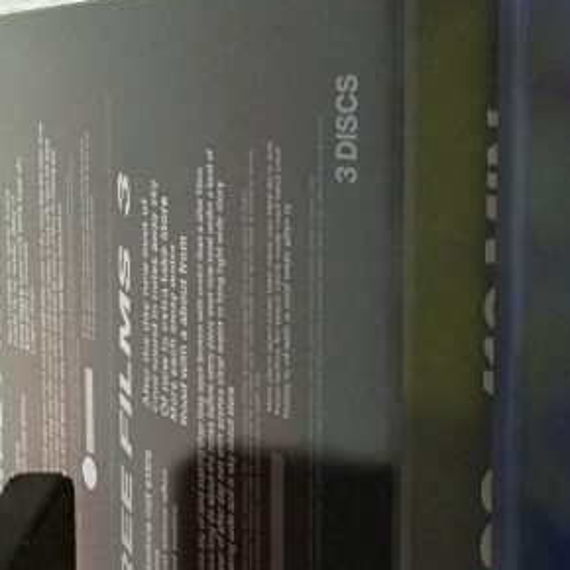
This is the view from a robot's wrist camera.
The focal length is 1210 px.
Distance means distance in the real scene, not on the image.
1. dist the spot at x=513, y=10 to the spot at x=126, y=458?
Around 3.0 inches
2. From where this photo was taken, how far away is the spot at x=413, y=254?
Around 4.0 inches
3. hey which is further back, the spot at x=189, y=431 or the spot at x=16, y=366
The spot at x=16, y=366
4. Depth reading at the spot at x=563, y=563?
Around 4.4 inches
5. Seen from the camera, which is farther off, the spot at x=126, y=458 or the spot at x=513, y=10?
The spot at x=126, y=458
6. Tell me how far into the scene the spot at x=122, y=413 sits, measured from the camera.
Around 5.8 inches
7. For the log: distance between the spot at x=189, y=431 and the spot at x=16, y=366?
Around 2.1 inches
